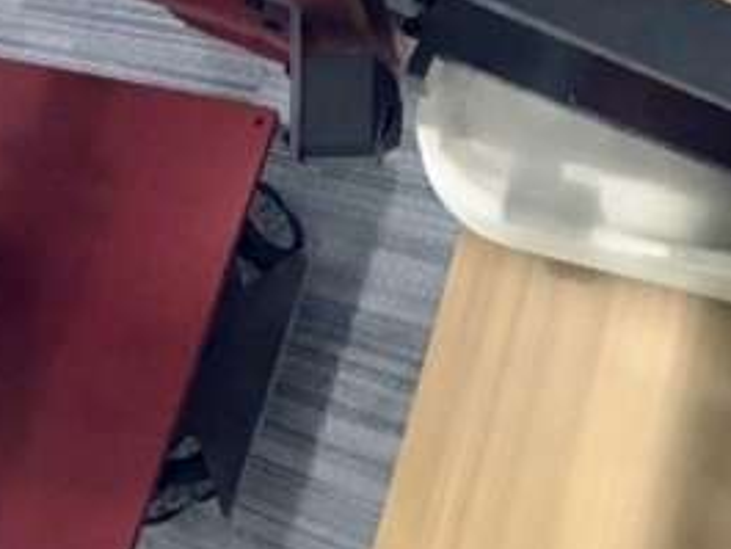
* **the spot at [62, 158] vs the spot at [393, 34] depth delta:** 0.853 m
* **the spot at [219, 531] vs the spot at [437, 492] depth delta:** 0.882 m
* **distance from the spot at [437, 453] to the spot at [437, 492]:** 0.012 m
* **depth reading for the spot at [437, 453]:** 0.299 m
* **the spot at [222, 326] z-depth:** 1.066 m
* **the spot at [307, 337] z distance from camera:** 1.154 m
